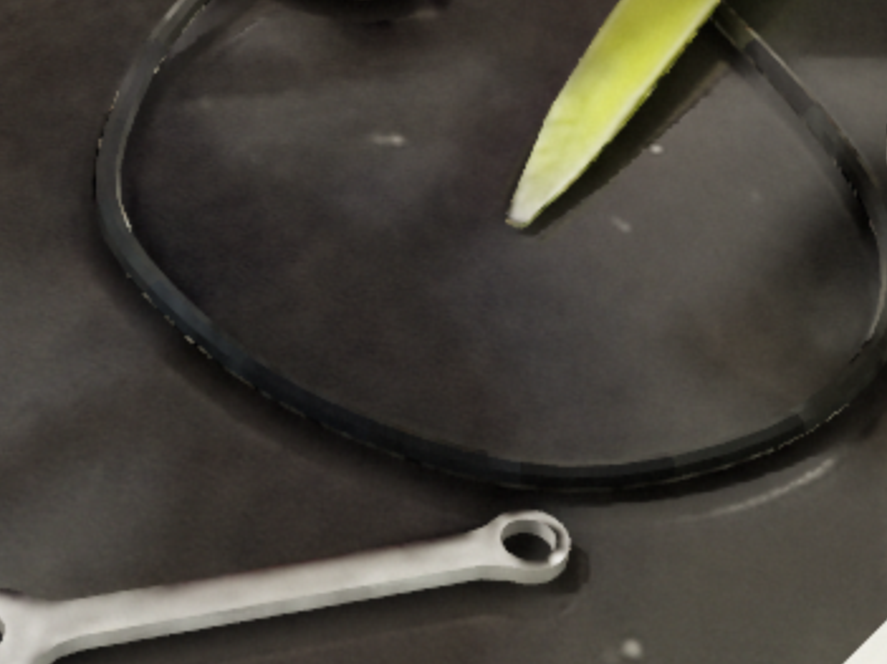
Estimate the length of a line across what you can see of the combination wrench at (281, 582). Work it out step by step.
Real size ≈ 12.6 cm
Opposite edges: (3, 638), (563, 526)
Size in pixels = √((563 − 3)² + (638 − 526)²) = 571 px
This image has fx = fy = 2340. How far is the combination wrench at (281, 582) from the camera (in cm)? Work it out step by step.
Distance = focal length × real size / size in pixels = 2340 × 12.6 / 571 = 51.6 cm
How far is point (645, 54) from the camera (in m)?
0.684
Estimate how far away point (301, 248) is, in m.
0.612
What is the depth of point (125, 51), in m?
0.680
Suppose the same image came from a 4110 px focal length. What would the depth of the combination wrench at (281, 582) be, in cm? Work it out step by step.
Distance = focal length × real size / size in pixels = 4110 × 12.6 / 571 = 90.7 cm
